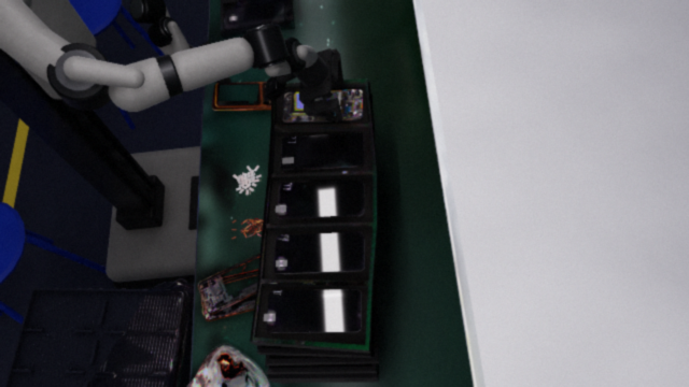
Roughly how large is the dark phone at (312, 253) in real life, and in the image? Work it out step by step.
True size ≈ 16.2 cm
Edge pixels: (274, 255), (364, 251)
Size in pixels = √((364 − 274)² + (255 − 251)²) = 90 px
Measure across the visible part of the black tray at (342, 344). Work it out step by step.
True size ≈ 44.0 cm
Edge pixels: (309, 348), (324, 122)
Size in pixels = √((324 − 309)² + (348 − 122)²) = 226 px
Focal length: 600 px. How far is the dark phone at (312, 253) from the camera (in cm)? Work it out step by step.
Depth = focal length × true size ÷ size in pixels = 600 × 16.2 ÷ 90 = 108.0 cm
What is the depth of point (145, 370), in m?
1.278
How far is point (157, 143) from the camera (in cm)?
239.8
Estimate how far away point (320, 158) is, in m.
1.160
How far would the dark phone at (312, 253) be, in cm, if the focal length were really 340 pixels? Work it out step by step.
Depth = focal length × true size ÷ size in pixels = 340 × 16.2 ÷ 90 = 61.2 cm
